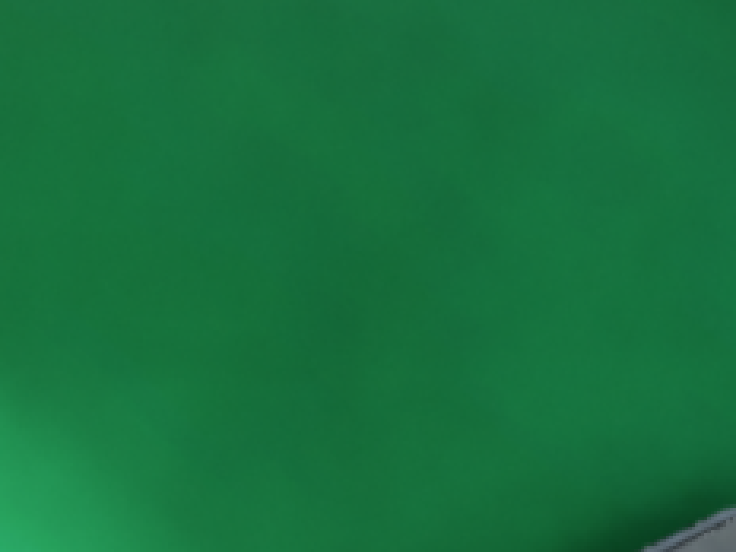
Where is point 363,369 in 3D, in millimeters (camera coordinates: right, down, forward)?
(-1, 12, 185)

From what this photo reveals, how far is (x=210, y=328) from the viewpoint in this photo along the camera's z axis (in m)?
0.187

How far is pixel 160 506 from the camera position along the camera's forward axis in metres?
0.171

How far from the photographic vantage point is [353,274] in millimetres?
194

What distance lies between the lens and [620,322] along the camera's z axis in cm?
19.2

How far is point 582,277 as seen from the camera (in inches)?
7.71

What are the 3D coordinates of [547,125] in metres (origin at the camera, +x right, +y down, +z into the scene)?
(0.024, -0.020, 0.212)

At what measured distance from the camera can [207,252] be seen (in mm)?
195

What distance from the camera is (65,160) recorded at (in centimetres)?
20.3

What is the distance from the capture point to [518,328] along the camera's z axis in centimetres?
19.0

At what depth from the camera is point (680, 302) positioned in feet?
0.637

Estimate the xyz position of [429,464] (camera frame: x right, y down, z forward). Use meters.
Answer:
(0.007, 0.022, 0.177)
